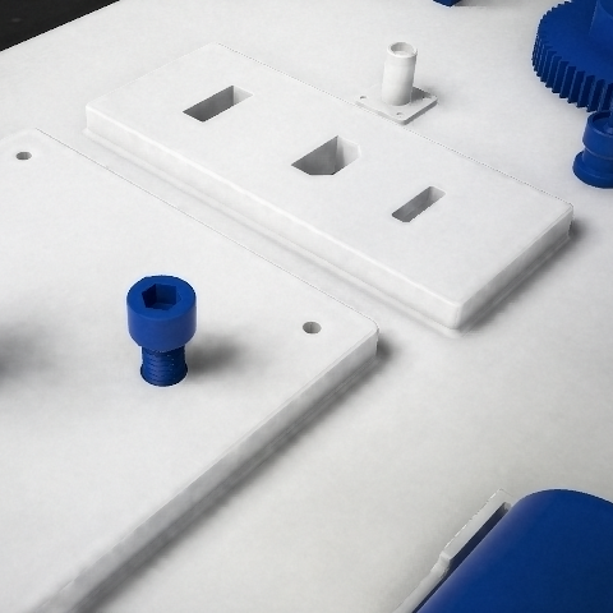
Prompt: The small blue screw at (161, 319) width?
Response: 1.2 centimeters

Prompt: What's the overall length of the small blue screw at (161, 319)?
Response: 2.2 centimeters

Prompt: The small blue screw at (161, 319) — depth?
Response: 19.2 centimeters

